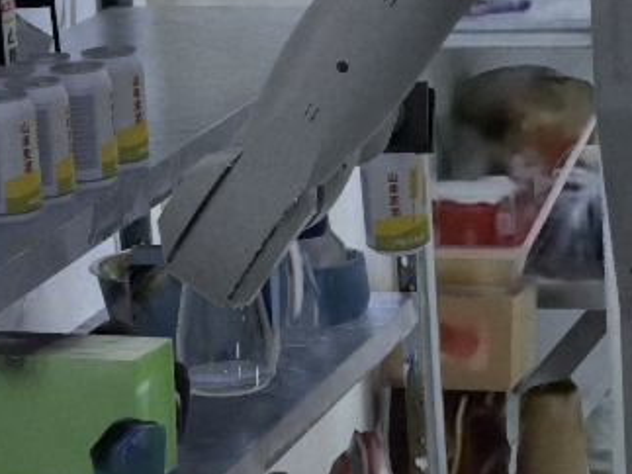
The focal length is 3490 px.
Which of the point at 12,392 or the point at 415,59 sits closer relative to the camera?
the point at 415,59

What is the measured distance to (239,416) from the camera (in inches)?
153.00

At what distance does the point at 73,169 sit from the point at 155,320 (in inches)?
29.95

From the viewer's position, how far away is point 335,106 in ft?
9.559

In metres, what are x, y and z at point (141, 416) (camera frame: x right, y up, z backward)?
(-0.180, -0.185, -3.611)

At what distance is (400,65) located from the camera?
9.714 feet

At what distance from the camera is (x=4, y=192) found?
3237mm

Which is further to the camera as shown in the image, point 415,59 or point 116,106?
point 116,106

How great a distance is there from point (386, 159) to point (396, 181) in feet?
0.079

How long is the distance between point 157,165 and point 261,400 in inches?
21.54

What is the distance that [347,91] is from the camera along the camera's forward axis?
115.04 inches

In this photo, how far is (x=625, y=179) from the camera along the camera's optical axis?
2.979 meters

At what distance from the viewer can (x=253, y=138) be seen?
289.3 cm

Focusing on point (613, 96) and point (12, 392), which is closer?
point (613, 96)

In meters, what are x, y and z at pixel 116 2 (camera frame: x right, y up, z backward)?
(-0.252, 0.295, -4.407)

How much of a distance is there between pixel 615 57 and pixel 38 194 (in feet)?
2.065

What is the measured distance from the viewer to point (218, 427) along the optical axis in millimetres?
3847
